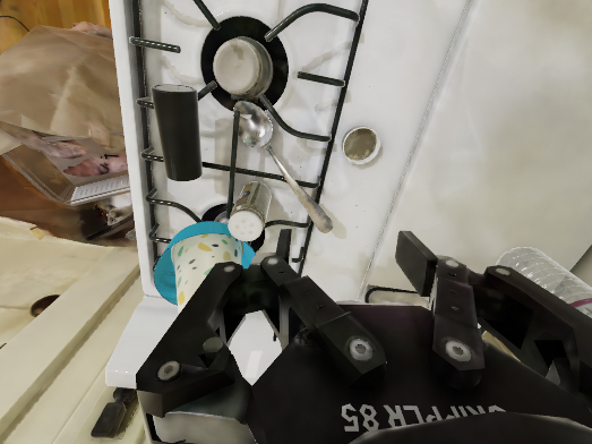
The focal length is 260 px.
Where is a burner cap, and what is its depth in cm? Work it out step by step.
Pixel: (242, 80)
Edges: (226, 91), (261, 44)
Size in pixels = √((261 - 226)² + (91 - 44)²) = 59 px
Physical size ≈ 6.5 cm
Distance from the camera = focal length × physical size / size in pixels = 260 × 6.5 / 59 = 28.6 cm
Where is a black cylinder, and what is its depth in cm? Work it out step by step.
Pixel: (181, 102)
Edges: (172, 83), (189, 181)
Size in pixels = √((189 - 172)² + (181 - 83)²) = 99 px
Physical size ≈ 9.6 cm
Distance from the camera = focal length × physical size / size in pixels = 260 × 9.6 / 99 = 25.2 cm
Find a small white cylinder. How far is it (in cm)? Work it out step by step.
Pixel: (365, 148)
Edges: (342, 144), (380, 144)
Size in pixels = 380 - 342 = 38 px
Physical size ≈ 4.5 cm
Distance from the camera = focal length × physical size / size in pixels = 260 × 4.5 / 38 = 30.8 cm
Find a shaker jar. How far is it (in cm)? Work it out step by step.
Pixel: (258, 201)
Edges: (238, 198), (269, 206)
Size in pixels = √((269 - 238)² + (206 - 198)²) = 32 px
Physical size ≈ 3.9 cm
Distance from the camera = focal length × physical size / size in pixels = 260 × 3.9 / 32 = 31.7 cm
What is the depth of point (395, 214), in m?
0.34
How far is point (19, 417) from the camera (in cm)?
34.1
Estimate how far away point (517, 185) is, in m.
0.32
